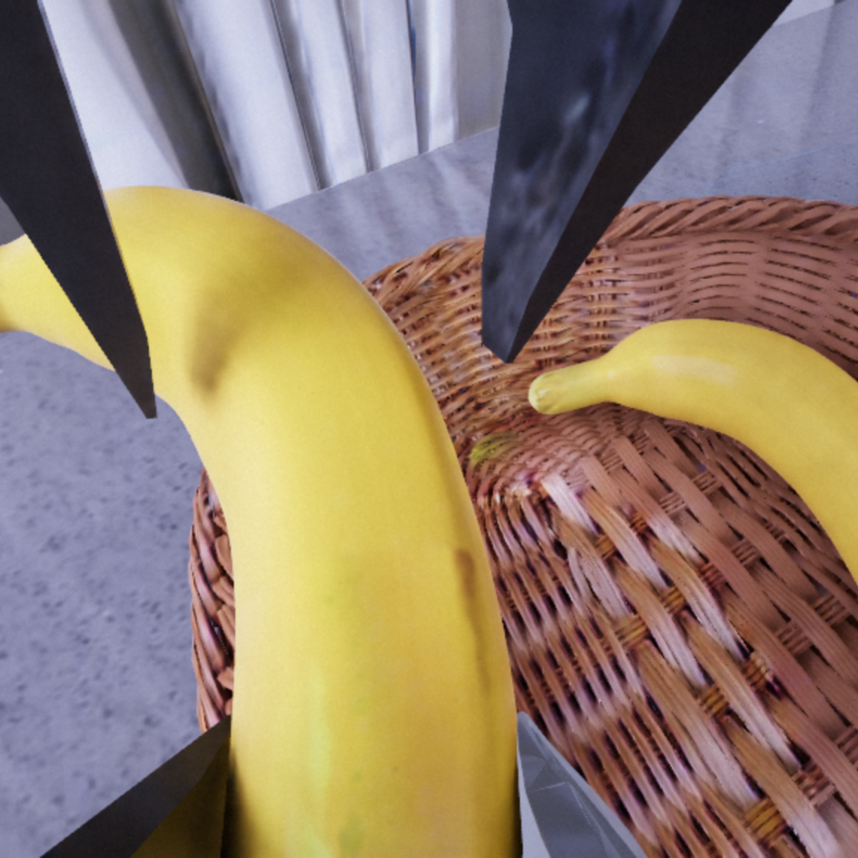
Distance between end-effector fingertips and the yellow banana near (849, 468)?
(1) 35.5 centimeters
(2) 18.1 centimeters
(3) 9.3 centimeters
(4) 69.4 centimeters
2
